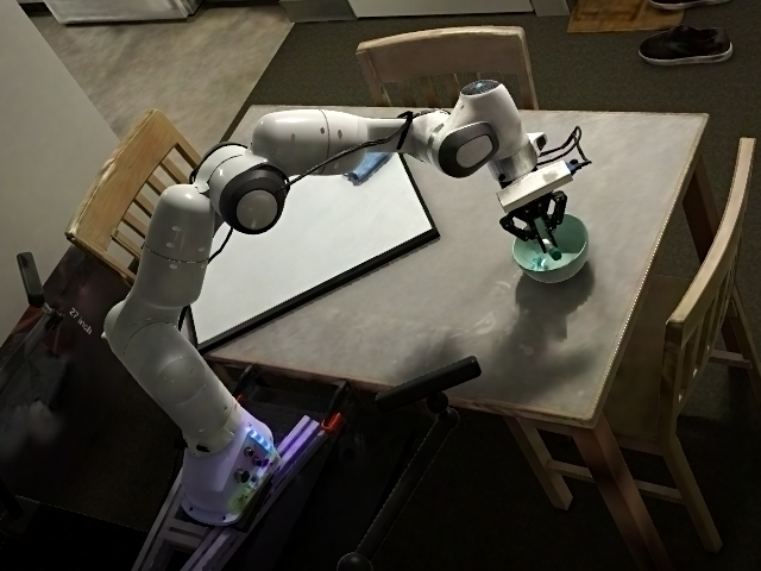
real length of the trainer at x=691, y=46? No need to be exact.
1 foot.
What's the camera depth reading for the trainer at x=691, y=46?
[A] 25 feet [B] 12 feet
B
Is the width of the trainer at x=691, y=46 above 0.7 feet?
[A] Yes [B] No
B
